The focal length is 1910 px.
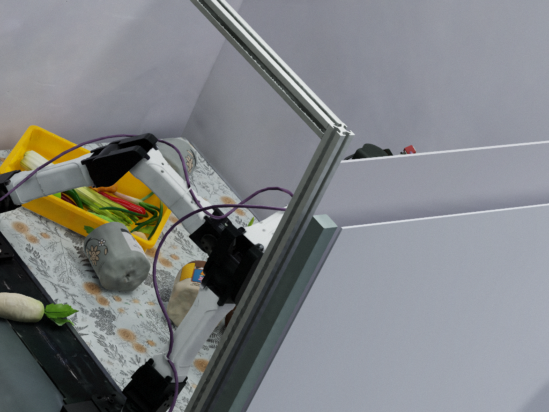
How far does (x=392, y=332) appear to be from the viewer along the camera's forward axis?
314.6 cm

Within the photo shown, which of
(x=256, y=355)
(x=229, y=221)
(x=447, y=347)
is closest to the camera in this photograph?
(x=256, y=355)

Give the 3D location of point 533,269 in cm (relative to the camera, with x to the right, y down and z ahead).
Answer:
(44.7, 11.0, 329.4)

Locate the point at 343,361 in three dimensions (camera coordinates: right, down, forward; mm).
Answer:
(112, 254, 3112)

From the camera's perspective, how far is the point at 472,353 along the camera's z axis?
3.366m

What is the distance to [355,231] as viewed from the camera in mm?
2870

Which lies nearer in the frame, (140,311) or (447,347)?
(447,347)

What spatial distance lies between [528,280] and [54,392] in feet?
3.207

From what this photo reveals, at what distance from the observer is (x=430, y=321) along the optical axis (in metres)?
3.197

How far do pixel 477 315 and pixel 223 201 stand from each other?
1320 mm

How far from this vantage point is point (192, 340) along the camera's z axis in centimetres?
356.4

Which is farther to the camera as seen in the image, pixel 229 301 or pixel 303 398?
pixel 229 301

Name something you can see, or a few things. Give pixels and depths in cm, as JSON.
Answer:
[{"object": "white radish", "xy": [28, 305], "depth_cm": 380.4}, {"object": "gray paper roll", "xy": [119, 267], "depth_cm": 398.4}]

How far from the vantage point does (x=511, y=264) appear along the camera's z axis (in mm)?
3234

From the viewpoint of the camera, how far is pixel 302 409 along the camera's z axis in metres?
3.135

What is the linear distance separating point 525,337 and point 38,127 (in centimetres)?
137.3

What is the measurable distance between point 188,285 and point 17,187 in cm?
41.7

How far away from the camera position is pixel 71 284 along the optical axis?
399.4 cm
